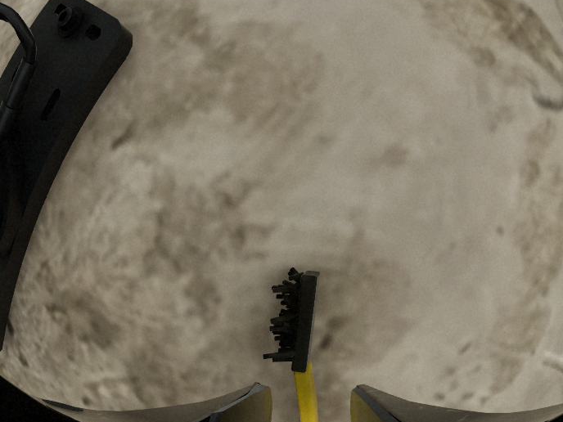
**Am I, at my fingertips, closer than 8 cm to the surface at (9, 93)? (Y/N)**
N

**Am I, at my fingertips, closer than 5 cm to the yellow handled brush? (Y/N)**
Y

**Am I, at my fingertips, closer than 20 cm to the surface at (33, 122)? (Y/N)**
Y

